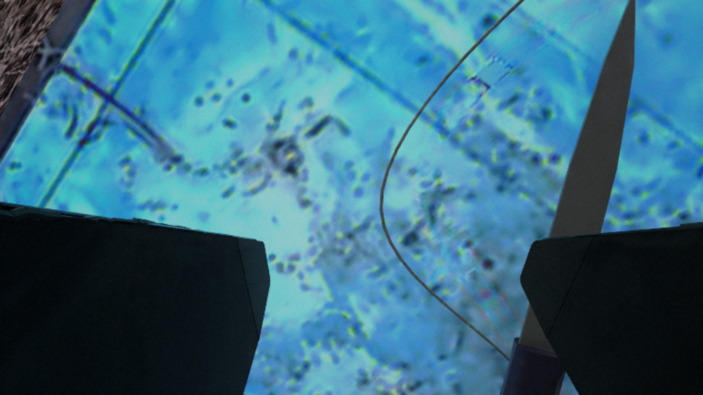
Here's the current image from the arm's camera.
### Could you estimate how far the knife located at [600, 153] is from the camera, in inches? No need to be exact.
The knife located at [600, 153] is at a depth of 5 inches.

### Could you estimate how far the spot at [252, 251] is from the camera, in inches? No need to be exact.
The spot at [252, 251] is at a depth of 3 inches.

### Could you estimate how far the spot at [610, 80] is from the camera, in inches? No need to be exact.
The spot at [610, 80] is at a depth of 5 inches.

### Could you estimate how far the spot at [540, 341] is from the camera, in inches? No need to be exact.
The spot at [540, 341] is at a depth of 6 inches.

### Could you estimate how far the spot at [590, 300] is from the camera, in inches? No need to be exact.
The spot at [590, 300] is at a depth of 2 inches.

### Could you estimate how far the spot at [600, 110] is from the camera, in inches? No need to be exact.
The spot at [600, 110] is at a depth of 5 inches.

